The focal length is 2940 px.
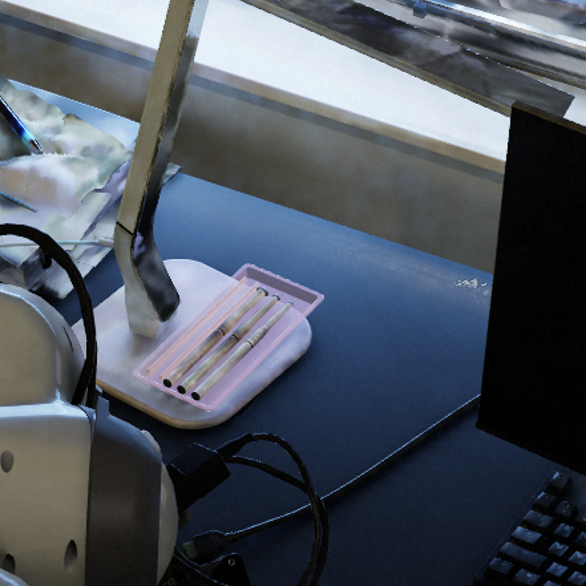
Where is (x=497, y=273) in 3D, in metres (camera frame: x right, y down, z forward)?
(0.157, -0.015, 2.257)

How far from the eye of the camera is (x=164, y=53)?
2383mm

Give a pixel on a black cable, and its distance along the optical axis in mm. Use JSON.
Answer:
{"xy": [207, 544], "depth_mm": 2373}

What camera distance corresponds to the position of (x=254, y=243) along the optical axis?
268.8cm

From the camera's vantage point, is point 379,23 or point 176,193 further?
point 176,193

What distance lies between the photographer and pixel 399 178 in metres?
2.811

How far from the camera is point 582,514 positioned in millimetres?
2352

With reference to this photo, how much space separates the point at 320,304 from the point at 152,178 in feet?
0.766

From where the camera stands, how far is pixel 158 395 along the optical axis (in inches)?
99.01

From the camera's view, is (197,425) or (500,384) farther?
(197,425)

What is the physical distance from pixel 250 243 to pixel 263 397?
21.1cm

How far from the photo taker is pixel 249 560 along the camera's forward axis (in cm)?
237.7

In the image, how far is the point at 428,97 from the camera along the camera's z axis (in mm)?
2777

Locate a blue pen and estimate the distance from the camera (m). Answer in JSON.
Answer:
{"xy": [23, 136], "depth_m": 2.701}

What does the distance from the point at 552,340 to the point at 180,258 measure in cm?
51.5

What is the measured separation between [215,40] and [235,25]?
0.031 meters

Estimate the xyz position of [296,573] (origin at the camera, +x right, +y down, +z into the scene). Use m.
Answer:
(0.003, 0.225, 2.365)

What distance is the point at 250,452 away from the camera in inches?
97.40

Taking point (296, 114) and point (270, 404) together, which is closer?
point (270, 404)
